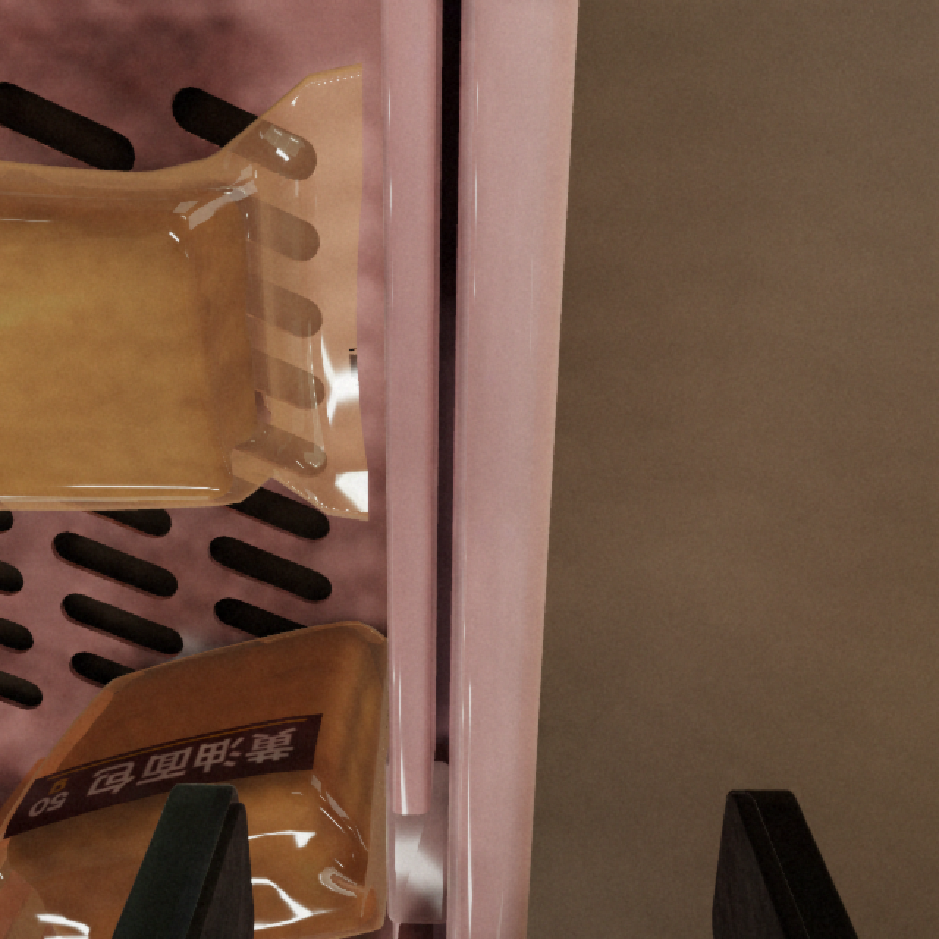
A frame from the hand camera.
Straight-line range from the fingertips to the bread pack at <247, 363>: twelve centimetres.
The end effector reaches pixel <712, 185> with its fingertips after moving five centimetres to the right, six centimetres up and fourteen centimetres forward.
Measured at the fingertips, my distance to pixel <643, 426> is fifteen centimetres.
